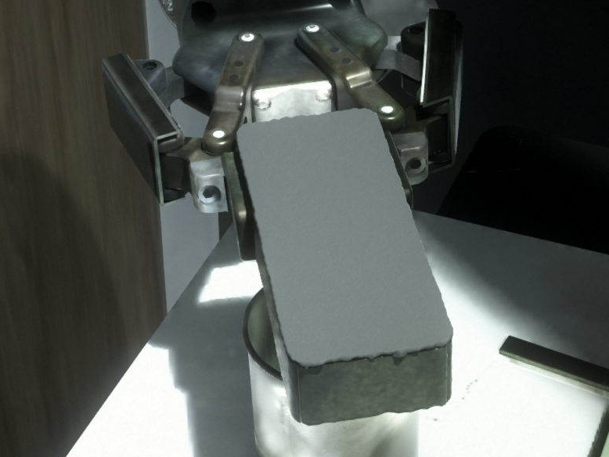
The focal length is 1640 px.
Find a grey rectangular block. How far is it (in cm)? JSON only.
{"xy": [335, 247], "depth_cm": 52.5}
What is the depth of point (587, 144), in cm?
83.5
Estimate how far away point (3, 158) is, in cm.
134.5
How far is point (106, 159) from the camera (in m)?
1.52
